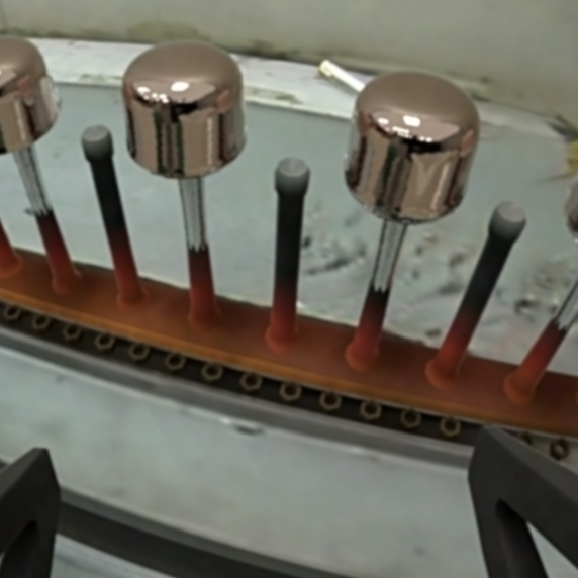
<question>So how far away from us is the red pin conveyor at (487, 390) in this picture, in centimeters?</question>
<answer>It's about 34.9 cm away.</answer>
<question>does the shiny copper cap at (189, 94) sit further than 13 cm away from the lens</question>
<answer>Yes</answer>
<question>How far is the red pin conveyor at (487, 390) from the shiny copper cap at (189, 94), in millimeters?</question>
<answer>~248 mm</answer>
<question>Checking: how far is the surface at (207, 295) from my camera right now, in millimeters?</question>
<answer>349 mm or so.</answer>
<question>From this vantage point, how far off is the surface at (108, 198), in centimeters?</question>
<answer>About 30.5 cm.</answer>
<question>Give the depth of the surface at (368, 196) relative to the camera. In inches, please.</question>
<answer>Estimated at 9.3 in.</answer>
